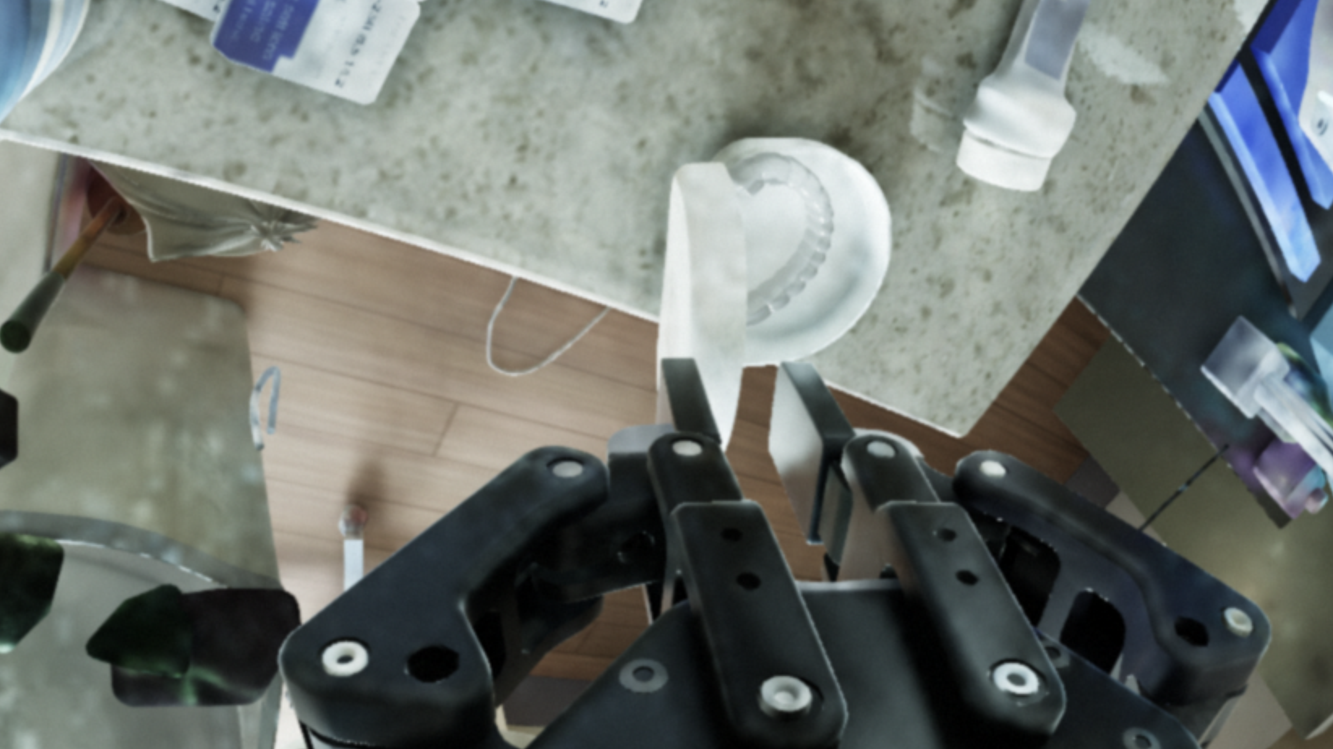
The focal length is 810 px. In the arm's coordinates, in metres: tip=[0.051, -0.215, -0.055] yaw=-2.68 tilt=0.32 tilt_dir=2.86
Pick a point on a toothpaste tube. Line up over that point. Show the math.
Toothpaste tube: at (1038, 72)
Spot straight below the gripper: (698, 349)
Gap right in the image ≈ 0.140 m
Gap up in the image ≈ 0.058 m
Image right, in the arm's axes = (cos(yaw), sin(yaw)) = (cos(-2.68), sin(-2.68)) = (-0.895, -0.445)
Image up, in the arm's axes = (-sin(yaw), cos(yaw)) = (0.445, -0.895)
Move = gap right × image right + gap up × image up = 0.140 × (-0.895, -0.445) + 0.058 × (0.445, -0.895) = (-0.099, -0.114) m
New position = tip + move = (0.051, -0.215) + (-0.099, -0.114) = (-0.048, -0.329) m
Length of the move = √((-0.099)² + (-0.114)²) = 0.151 m
Lined up before moving (within 0.02 m)? 0.151 ≥ 0.02, so no
